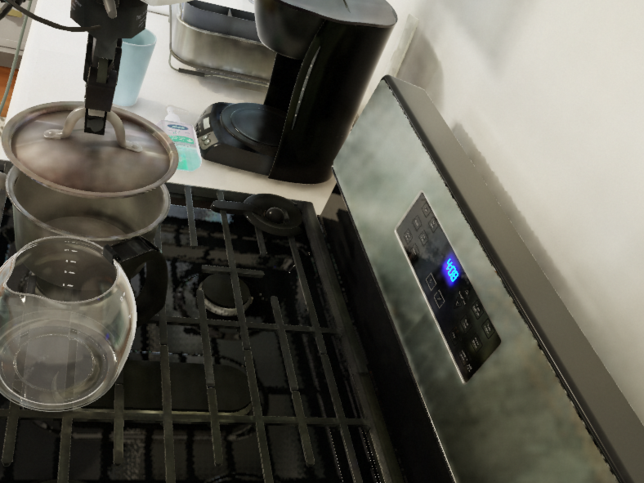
Question: please estimate depth for the black coffee machine at (288, 136)
Answer: The camera's distance to the black coffee machine at (288, 136) comes out to 1224 millimeters.

Question: Does the spot at pixel (60, 51) lie beyond 2000 millimeters of the camera? (Y/N)
Answer: N

Question: what depth is the steel dish rack at (244, 56) at
Answer: The steel dish rack at (244, 56) is at a depth of 1435 millimeters.

Question: How far away from the viewer does the metal pot lid at (42, 154) sit?
Answer: The camera sees the metal pot lid at (42, 154) at a depth of 790 millimeters.

Question: Estimate the camera's range to the glass coffee pot at (51, 358).
Answer: Seen from the camera, the glass coffee pot at (51, 358) lies at a depth of 669 millimeters.

Question: Any idea how far the stove at (337, 301) is from the spot at pixel (60, 51)?
Answer: Between the stove at (337, 301) and the spot at pixel (60, 51), the distance is 797 millimeters.

Question: Say the depth of the stove at (337, 301).
Answer: The range from the camera to the stove at (337, 301) is 1009 millimeters.

